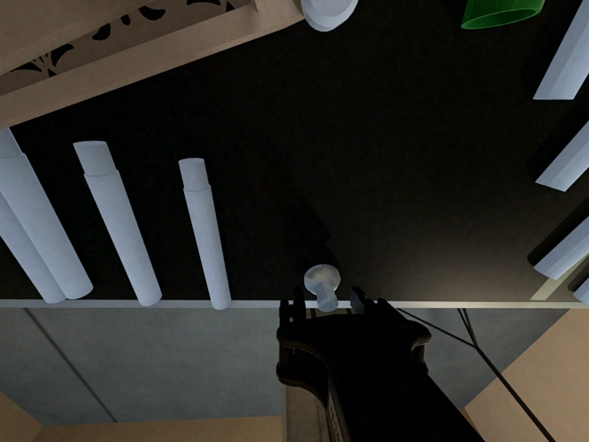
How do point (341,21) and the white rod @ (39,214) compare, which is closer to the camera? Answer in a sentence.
Between point (341,21) and the white rod @ (39,214), the one that comes first in depth is point (341,21).
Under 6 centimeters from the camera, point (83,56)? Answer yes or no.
no
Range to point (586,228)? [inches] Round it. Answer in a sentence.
Point (586,228) is at a depth of 7 inches.
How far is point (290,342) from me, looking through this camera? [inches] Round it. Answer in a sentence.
Measured from the camera, point (290,342) is 4 inches away.
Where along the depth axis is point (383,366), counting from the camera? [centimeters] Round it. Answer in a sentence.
The z-distance from the camera to point (383,366) is 9 centimeters.
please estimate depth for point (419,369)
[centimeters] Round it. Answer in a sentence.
Point (419,369) has a depth from the camera of 9 centimeters.
